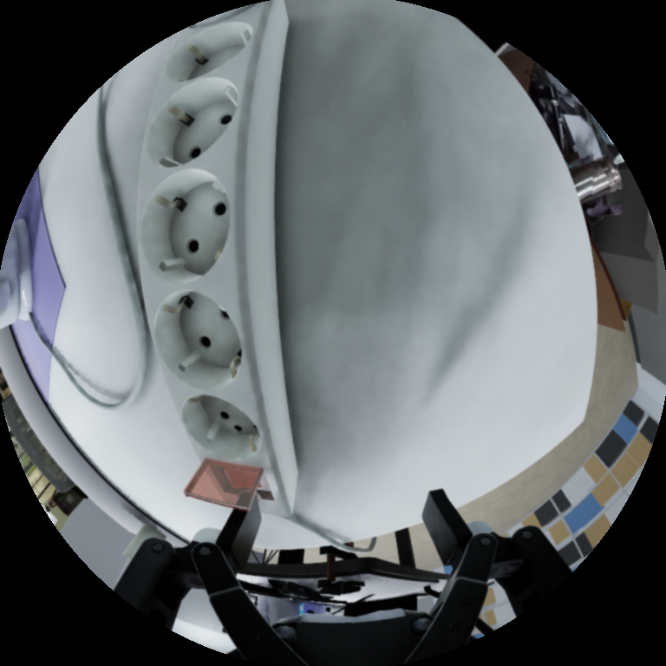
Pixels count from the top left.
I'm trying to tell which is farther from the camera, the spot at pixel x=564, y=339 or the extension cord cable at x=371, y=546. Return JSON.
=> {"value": "extension cord cable at x=371, y=546"}
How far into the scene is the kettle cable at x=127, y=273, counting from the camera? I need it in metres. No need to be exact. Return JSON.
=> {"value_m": 0.10}
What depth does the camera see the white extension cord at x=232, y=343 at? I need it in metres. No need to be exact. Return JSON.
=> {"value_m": 0.09}
